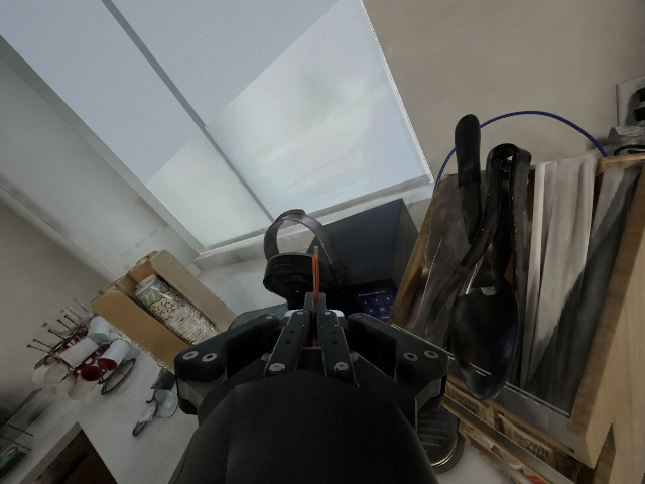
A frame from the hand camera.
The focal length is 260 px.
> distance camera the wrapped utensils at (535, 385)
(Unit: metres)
0.203 meters
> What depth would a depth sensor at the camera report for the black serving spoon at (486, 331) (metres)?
0.230 meters
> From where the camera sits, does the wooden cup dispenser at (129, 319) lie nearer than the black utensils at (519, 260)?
no
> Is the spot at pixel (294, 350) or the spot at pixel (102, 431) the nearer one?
the spot at pixel (294, 350)
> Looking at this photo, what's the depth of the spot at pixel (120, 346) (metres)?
1.312 meters
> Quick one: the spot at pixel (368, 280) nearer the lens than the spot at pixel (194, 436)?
no
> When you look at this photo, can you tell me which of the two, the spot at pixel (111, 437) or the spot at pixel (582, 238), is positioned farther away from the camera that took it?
the spot at pixel (111, 437)
